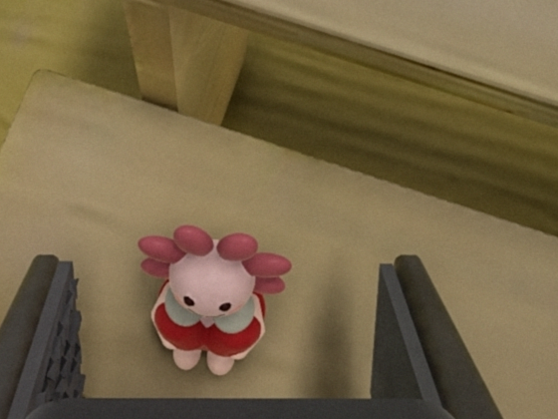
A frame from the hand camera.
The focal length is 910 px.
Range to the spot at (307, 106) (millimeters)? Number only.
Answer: 315
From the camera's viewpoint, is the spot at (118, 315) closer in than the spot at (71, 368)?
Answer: nope
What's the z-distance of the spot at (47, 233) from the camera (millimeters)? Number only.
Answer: 193
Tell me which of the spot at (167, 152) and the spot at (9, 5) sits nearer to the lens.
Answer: spot at (167, 152)
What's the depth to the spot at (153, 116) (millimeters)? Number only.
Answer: 200
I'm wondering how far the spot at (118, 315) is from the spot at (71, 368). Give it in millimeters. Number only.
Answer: 51
